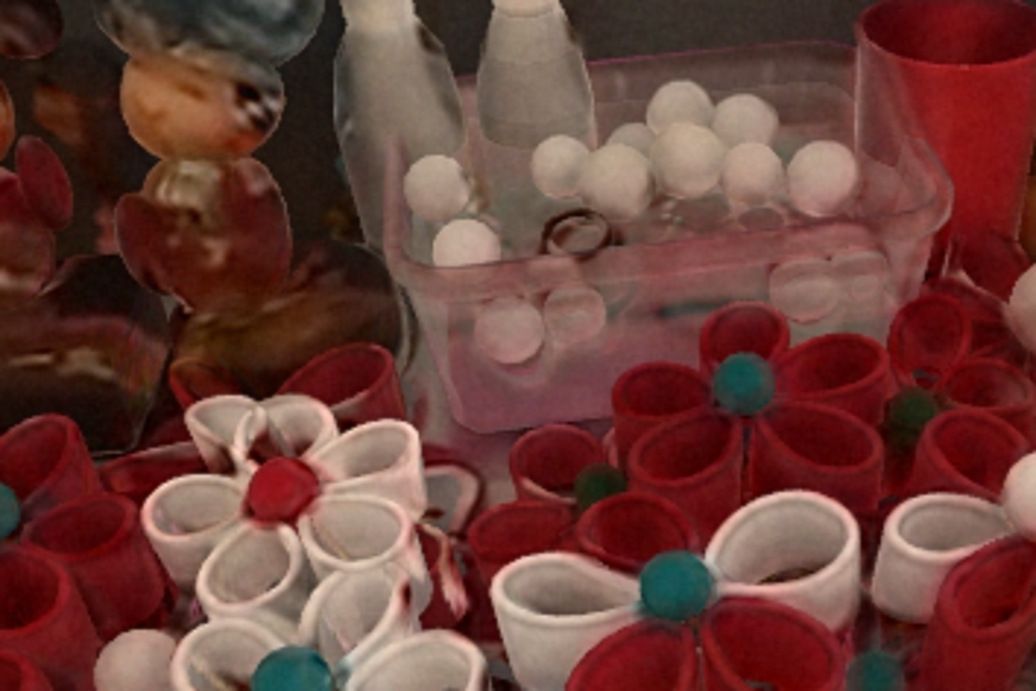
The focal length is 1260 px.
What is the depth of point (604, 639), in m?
0.155
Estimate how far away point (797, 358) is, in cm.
20.4
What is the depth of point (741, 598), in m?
0.159
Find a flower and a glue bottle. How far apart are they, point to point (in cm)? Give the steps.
Flower: at (583, 607), depth ≈ 17.2 cm
Glue bottle: at (425, 106), depth ≈ 25.0 cm
Gap in the image plane ≈ 9.5 cm
Depth gap = 25.0 - 17.2 = 7.8 cm
Total distance = √(gap in the image plane² + depth gap²) = √(9.5² + 7.8²) = 12.3 cm
